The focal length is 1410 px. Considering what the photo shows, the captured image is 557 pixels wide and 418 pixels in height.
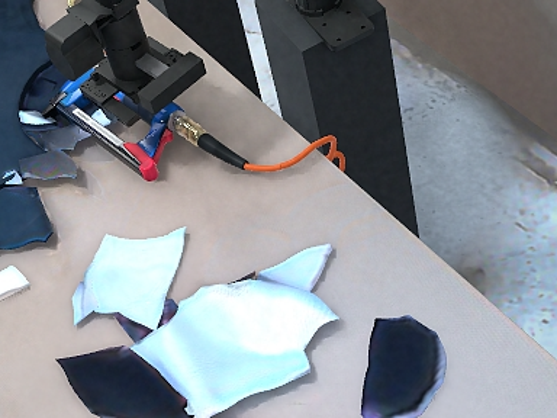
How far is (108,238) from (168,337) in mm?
199

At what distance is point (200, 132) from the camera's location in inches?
73.42

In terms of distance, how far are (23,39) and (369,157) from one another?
55.6 cm

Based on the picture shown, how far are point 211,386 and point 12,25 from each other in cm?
75.1

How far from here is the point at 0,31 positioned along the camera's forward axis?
209.5 centimetres

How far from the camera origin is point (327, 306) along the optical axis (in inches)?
65.09

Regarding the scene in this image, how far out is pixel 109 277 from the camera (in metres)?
1.755

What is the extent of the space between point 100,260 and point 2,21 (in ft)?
1.677

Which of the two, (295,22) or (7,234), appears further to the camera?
(295,22)

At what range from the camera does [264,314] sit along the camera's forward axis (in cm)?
167.2

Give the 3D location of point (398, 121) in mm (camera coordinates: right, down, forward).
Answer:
(185, -136, 2177)

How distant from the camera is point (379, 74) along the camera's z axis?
2.088 meters

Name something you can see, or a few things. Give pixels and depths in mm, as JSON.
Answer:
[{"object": "orange hose", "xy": [332, 140], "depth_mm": 1866}, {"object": "dark scrap", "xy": [411, 350], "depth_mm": 1616}, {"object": "white triangular scrap", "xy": [13, 277], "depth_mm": 1788}, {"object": "large pale blue scrap", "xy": [251, 328], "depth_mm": 1671}]

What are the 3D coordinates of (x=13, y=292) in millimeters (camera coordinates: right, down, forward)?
(-333, 105, 1773)

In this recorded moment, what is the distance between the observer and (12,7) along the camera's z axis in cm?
212.5

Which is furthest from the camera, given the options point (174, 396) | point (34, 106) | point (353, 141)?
point (353, 141)

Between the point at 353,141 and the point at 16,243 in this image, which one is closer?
the point at 16,243

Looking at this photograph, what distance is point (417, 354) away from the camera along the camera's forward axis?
5.286 feet
